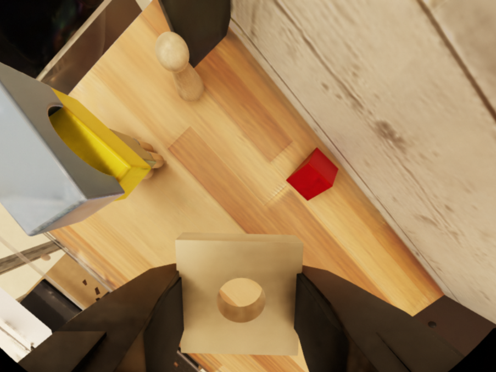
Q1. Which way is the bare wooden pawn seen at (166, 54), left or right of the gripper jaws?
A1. left

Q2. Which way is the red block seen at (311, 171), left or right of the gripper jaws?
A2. right

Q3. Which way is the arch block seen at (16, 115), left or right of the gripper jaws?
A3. left

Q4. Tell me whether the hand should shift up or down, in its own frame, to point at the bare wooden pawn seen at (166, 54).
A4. up

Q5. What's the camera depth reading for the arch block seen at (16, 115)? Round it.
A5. 0.07 m

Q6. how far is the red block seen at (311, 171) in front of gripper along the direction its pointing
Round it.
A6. 0.11 m

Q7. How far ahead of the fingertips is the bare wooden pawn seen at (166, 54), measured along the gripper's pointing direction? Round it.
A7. 0.06 m

